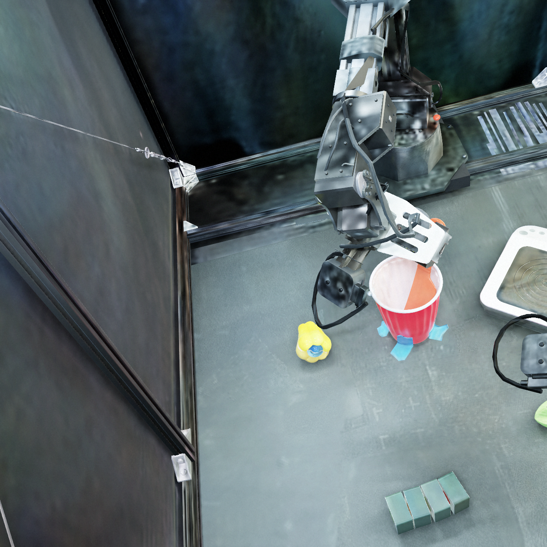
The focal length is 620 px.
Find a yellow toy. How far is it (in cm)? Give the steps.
Position in the image: (310, 333)
Opposite edges: (299, 337), (327, 336)
Apparent span = sqrt((327 - 299)^2 + (337 - 336)^2) = 28 px
Real span: about 4.3 cm
Depth = focal length * real span / apparent span = 620 * 4.3 / 28 = 95.2 cm
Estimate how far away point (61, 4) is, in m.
0.837
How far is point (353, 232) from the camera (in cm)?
66.3
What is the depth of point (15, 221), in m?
0.517
